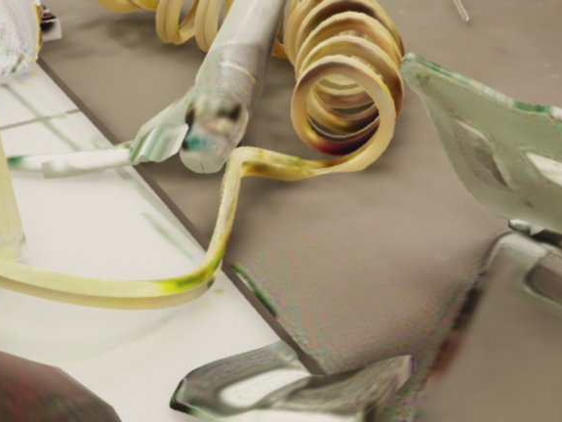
Input: Distance between the grey handpiece seen at x=214, y=120 and the grey stand seen at x=554, y=179 please
Reply in plain English.
Output: I get 5.6 inches.
Input: Distance between the beige coiled cord seen at x=318, y=70 and the beige cable seen at x=143, y=296 please
Reply in plain English.
Output: I get 4.2 inches.
Input: Distance between the spot at x=280, y=102 and the spot at x=503, y=420 please
Reply in plain English.
Output: I get 8.4 inches.
